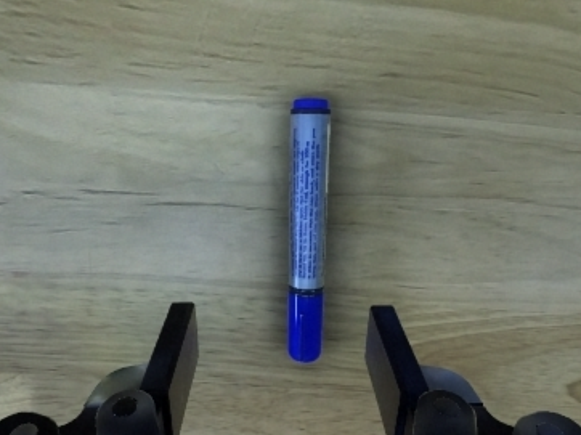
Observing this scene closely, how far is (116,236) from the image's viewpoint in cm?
22.8

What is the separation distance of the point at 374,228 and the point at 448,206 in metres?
0.04

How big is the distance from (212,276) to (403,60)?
0.14 meters

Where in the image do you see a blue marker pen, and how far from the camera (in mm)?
[302,134], 205 mm

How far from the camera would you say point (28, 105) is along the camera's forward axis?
0.22m

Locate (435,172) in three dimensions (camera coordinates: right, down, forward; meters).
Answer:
(0.071, -0.022, 0.229)

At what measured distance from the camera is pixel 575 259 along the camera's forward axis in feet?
0.78

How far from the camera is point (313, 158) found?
8.10 inches

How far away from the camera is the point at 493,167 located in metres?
0.23

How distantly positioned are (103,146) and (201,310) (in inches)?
3.81

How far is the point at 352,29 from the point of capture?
0.709ft

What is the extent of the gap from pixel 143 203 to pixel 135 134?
3.4cm

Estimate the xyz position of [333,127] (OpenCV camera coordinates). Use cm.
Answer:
(2.0, -4.4, 22.3)

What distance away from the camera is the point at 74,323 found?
9.22 inches

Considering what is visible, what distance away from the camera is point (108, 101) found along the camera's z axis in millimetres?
217
